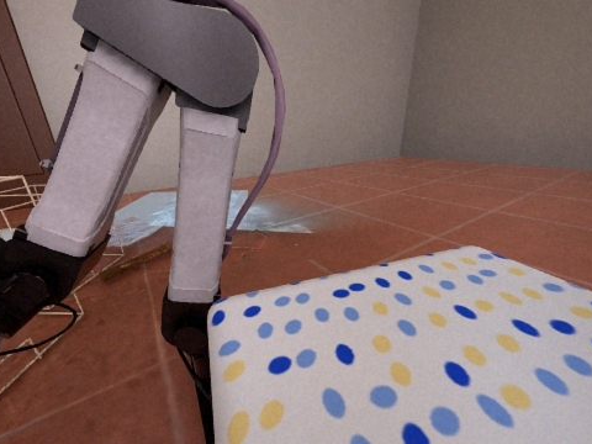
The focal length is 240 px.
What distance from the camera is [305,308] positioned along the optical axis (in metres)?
0.138

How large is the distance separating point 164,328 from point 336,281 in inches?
8.22

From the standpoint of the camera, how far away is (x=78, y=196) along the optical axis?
184 millimetres

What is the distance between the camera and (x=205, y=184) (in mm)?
217

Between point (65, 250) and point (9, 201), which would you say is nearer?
point (65, 250)

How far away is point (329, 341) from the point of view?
119 mm

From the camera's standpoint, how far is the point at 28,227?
0.173 metres

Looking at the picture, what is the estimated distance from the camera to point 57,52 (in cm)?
107.3

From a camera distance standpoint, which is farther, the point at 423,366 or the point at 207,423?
the point at 207,423

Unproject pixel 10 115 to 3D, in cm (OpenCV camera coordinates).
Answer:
(-149.4, -55.6, 100.8)

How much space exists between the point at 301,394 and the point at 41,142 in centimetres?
182.7

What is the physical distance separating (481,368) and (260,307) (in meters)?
0.100

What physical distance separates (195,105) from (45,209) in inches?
6.33

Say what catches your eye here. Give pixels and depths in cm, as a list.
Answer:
- brown stick [160,248]: 66.5 cm

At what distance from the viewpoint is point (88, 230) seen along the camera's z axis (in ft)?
0.633

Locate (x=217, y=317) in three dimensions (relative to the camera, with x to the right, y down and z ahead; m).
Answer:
(-0.047, 0.054, 0.130)

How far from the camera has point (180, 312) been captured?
246 millimetres

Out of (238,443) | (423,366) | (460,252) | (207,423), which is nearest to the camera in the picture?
(238,443)
